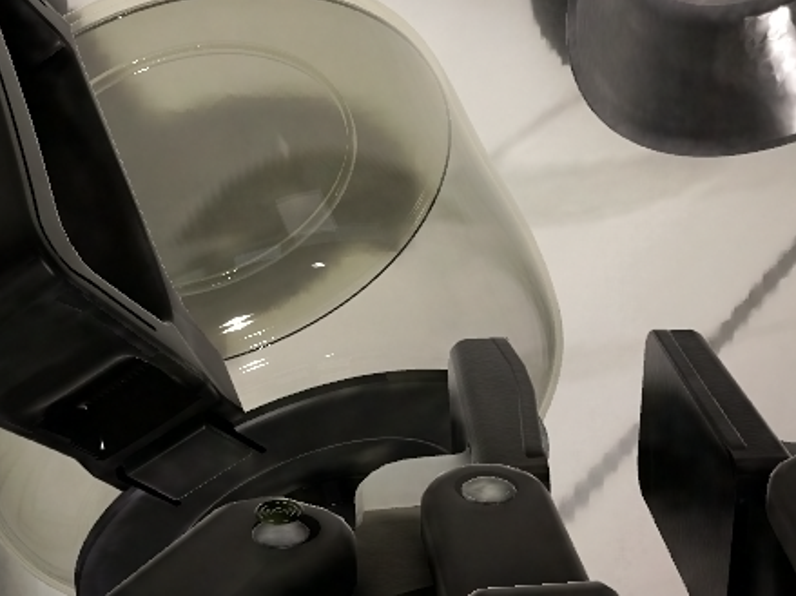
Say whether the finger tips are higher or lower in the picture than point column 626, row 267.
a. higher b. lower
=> b. lower
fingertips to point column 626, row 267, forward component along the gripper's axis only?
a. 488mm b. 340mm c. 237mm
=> c. 237mm
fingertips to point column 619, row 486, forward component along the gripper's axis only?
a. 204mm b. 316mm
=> b. 316mm
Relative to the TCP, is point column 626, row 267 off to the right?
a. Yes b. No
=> a. Yes
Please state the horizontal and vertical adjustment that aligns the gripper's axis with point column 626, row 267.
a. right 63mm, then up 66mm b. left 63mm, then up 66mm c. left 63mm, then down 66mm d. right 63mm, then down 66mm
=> d. right 63mm, then down 66mm
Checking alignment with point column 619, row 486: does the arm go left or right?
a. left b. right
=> b. right
